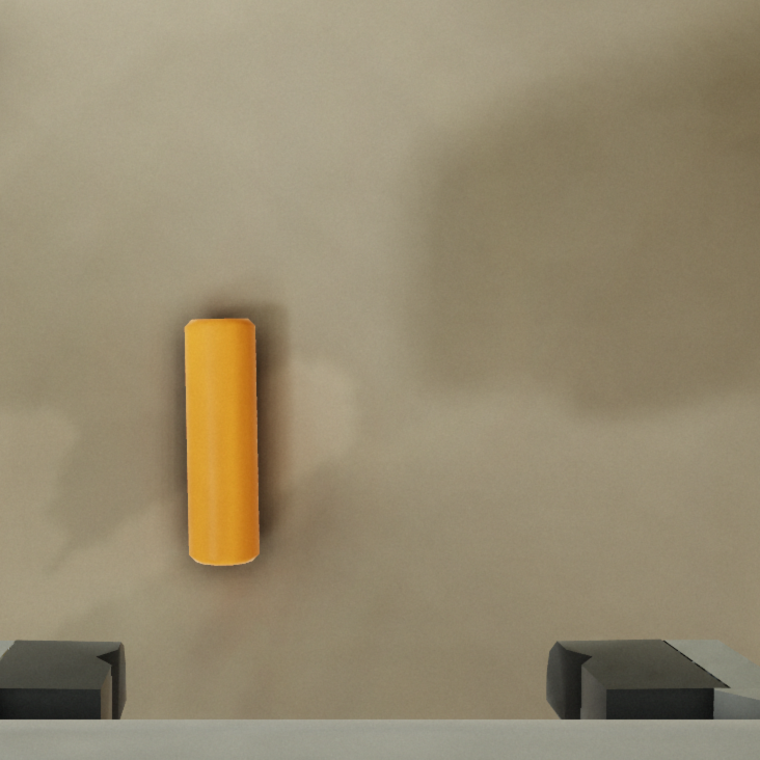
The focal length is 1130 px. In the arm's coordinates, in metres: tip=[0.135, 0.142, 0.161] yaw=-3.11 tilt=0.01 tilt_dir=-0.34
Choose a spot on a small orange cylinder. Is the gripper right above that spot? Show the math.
Small orange cylinder: pixel (227, 345)
Going straight down, the gripper lands at: (298, 530)
Offset right in the image: about -0.013 m
Offset up in the image: about 0.034 m
Image right, in the arm's axes = (cos(yaw), sin(yaw)) = (cos(-3.11), sin(-3.11)) = (-1.000, -0.032)
Image up, in the arm's axes = (-sin(yaw), cos(yaw)) = (0.032, -1.000)
Move = offset right * image right + offset up * image up = -0.013 * (-1.000, -0.032) + 0.034 * (0.032, -1.000) = (0.014, -0.034) m
New position = tip + move = (0.135, 0.142) + (0.014, -0.034) = (0.149, 0.108) m
Length of the move = sqrt(0.014^2 + (-0.034)^2) = 0.037 m
Lined up (within 0.02 m)? 0.037 >= 0.02, so no
